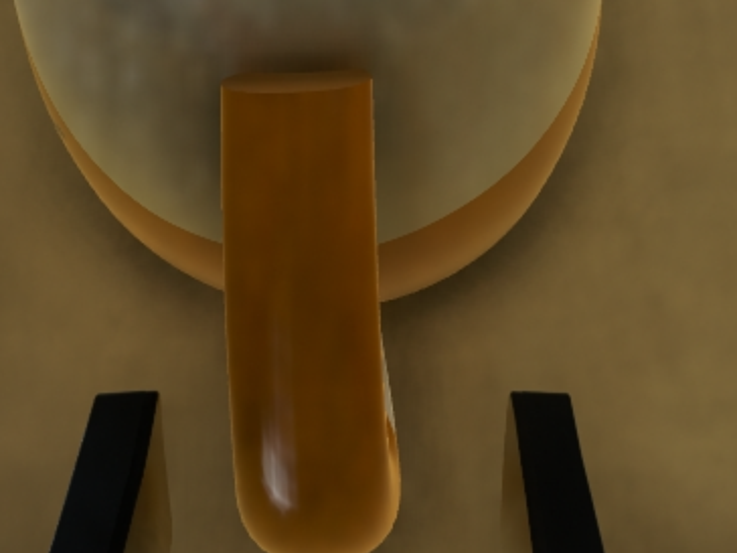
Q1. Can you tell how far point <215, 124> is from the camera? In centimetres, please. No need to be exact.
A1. 16

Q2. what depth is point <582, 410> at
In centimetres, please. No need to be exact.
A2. 22

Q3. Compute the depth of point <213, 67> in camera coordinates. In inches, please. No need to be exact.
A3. 6

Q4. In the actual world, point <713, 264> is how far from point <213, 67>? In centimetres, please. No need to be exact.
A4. 11

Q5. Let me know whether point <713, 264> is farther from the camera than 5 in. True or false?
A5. true

